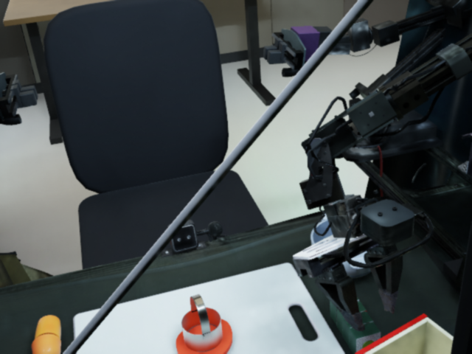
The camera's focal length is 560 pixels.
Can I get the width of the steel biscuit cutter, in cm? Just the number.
5.7

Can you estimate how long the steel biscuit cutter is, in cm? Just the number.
8.2

